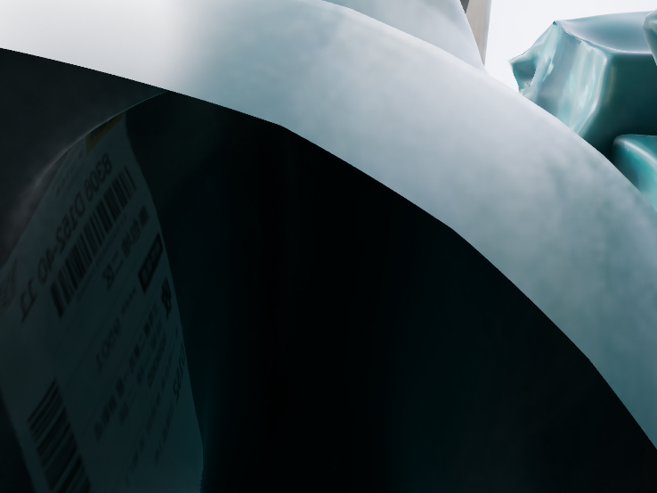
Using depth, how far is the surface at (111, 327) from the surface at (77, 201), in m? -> Straight line: 0.026 metres.
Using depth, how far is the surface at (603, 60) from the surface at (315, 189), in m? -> Straight line: 0.386 metres.
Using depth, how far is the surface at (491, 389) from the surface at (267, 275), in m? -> Straight line: 0.146 metres.
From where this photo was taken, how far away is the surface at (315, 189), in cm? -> Estimated at 25.0 centimetres.
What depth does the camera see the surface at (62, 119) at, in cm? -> About 6.4 centimetres from the camera.
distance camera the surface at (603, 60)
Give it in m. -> Somewhere near 0.545 metres.
